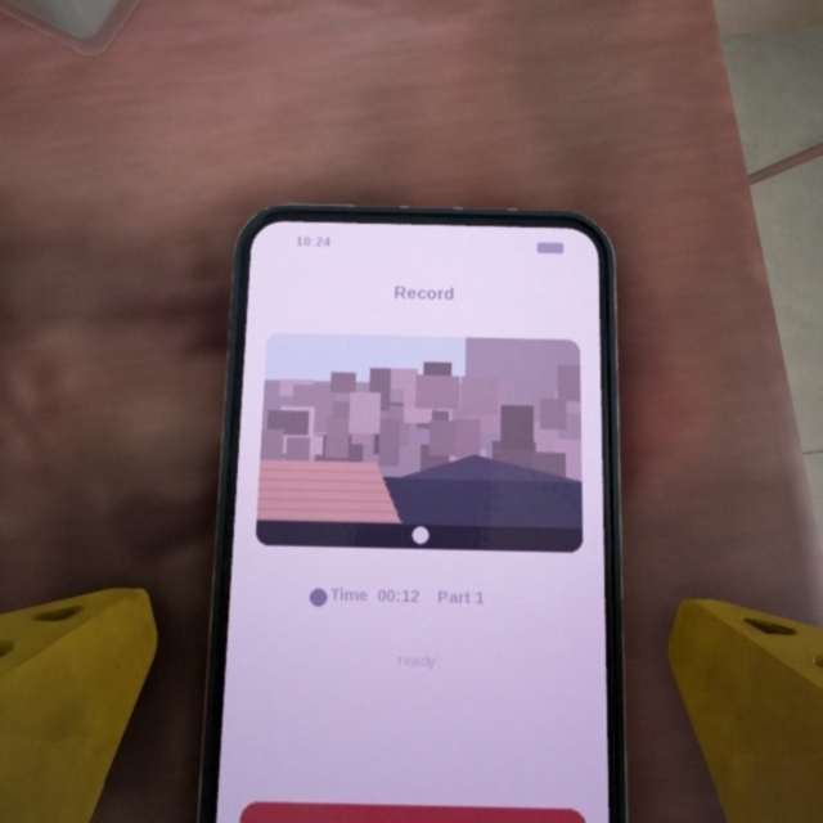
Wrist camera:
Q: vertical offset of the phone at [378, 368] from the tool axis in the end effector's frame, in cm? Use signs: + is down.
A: -3.9
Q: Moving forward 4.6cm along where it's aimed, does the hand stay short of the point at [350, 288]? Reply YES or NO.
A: NO.
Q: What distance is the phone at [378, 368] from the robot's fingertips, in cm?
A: 4.6
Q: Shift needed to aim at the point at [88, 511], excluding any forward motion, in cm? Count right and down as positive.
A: (-6.6, -1.1)
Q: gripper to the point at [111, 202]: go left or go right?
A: left
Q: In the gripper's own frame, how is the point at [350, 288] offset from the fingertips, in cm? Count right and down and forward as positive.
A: (-1.2, -5.3, 3.1)
